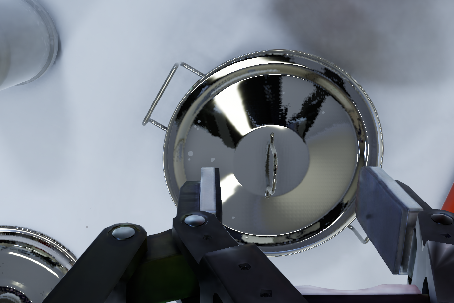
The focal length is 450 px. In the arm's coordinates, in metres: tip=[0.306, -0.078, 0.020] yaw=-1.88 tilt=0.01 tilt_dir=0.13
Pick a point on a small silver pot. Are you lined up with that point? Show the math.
Small silver pot: at (374, 113)
Going straight down, the gripper lands at: (275, 162)
Error right in the picture ~ 0.045 m
Error up in the picture ~ 0.019 m
Picture right, in the arm's axes = (cos(yaw), sin(yaw)) = (cos(-1.88), sin(-1.88)) = (-0.304, -0.953)
Picture up, in the arm's axes = (-sin(yaw), cos(yaw)) = (0.953, -0.304)
Move = error right * picture right + error up * picture up = 0.045 * (-0.304, -0.953) + 0.019 * (0.953, -0.304) = (0.004, -0.049) m
Goal = tip + move = (0.306, -0.078) + (0.004, -0.049) = (0.310, -0.127) m
Distance to move = sqrt(0.004**2 + (-0.049)**2) = 0.049 m
Lined up (within 0.02 m)? 0.049 >= 0.02, so no
